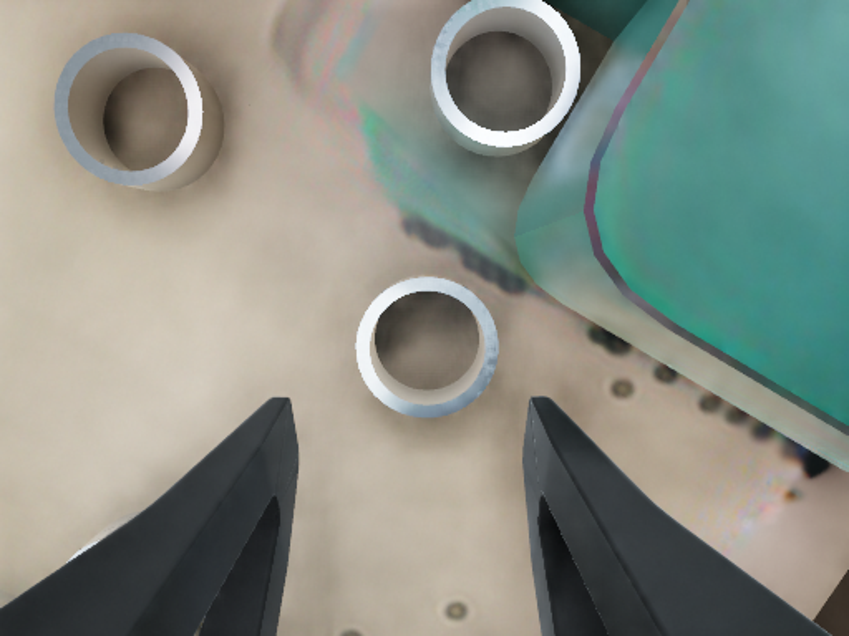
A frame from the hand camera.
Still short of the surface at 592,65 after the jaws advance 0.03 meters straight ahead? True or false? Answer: True
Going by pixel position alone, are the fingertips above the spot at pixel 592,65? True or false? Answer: False
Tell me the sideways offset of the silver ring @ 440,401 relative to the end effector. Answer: Right: 0.005 meters
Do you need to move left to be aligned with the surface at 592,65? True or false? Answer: False
